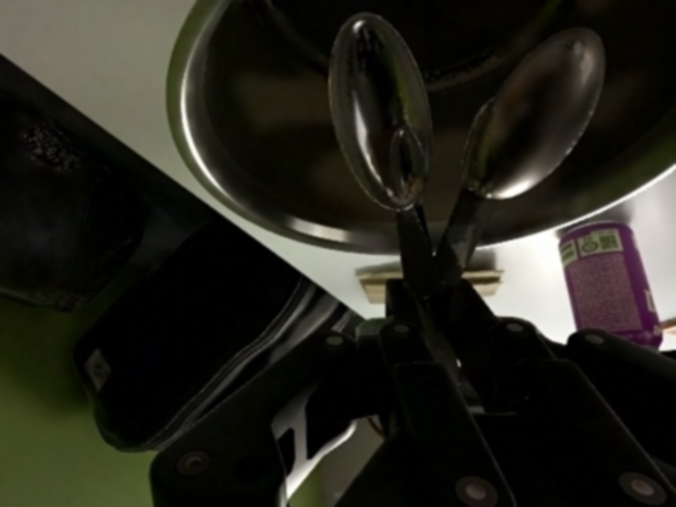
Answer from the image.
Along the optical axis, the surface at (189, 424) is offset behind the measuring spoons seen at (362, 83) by 69.5 cm.
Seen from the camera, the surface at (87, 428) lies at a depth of 91.7 cm.
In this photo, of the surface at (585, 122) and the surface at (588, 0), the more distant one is the surface at (588, 0).
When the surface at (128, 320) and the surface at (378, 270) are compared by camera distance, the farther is the surface at (128, 320).
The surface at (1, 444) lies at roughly 76.5 cm from the camera.
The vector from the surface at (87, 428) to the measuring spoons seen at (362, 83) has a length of 101.4 cm.
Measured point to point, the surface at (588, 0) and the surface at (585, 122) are 12.0 cm apart.
